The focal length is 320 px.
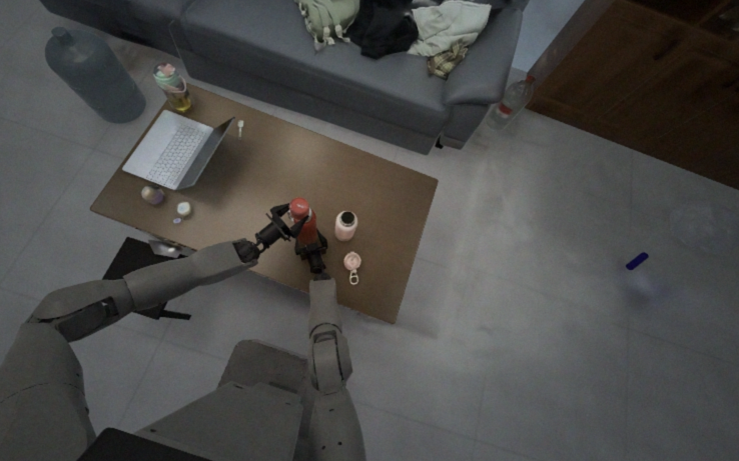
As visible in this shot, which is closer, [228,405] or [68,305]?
[228,405]

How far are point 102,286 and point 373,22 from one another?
1662 millimetres

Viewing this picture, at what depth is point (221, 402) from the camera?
0.56 metres

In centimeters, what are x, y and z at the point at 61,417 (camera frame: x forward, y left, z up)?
(46.0, 45.0, -27.3)

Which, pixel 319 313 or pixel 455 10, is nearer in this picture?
pixel 319 313

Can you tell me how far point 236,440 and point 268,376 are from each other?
100.3 cm

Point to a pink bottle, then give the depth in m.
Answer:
[344, 218], 1.292 m

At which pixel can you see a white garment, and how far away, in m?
[464,27], 1.652 m

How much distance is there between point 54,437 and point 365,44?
1860 millimetres

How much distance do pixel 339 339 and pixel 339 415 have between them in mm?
217

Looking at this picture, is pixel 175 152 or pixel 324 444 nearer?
pixel 324 444

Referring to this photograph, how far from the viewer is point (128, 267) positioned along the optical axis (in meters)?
1.27

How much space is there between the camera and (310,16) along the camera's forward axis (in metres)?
1.69

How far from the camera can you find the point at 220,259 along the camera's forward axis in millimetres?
915

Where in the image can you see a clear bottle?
(175,85)

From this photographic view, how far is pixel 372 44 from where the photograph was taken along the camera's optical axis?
1.71 meters

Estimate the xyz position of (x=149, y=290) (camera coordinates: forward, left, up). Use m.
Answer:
(0.790, 0.548, -0.150)

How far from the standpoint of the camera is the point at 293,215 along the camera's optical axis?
1016 millimetres

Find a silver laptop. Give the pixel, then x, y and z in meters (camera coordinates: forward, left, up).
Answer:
[184,157], at (1.347, 0.784, 0.307)

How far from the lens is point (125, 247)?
1.29 metres

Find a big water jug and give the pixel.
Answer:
[98, 86]

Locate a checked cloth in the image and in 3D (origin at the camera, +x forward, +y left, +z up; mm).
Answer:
[457,54], at (1692, -451, 917)

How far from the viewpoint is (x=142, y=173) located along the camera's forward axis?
4.264 feet
